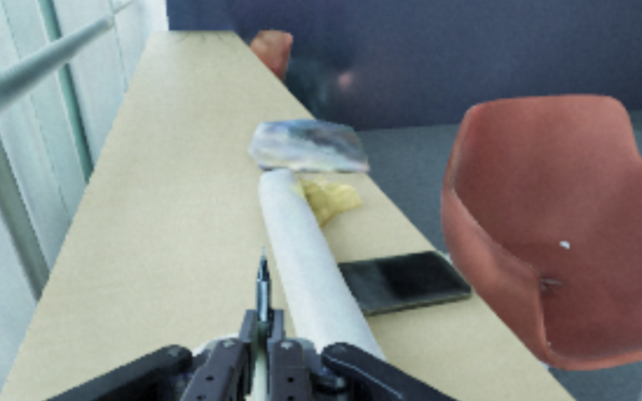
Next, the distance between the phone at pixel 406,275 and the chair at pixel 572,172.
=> 887 mm.
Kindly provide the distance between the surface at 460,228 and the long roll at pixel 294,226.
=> 482 mm.
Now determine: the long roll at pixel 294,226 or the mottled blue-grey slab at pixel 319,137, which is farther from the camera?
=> The mottled blue-grey slab.
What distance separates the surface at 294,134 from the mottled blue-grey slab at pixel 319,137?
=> 53 mm.
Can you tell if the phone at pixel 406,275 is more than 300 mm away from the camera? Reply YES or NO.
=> YES.
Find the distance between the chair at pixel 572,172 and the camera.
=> 1098 mm.
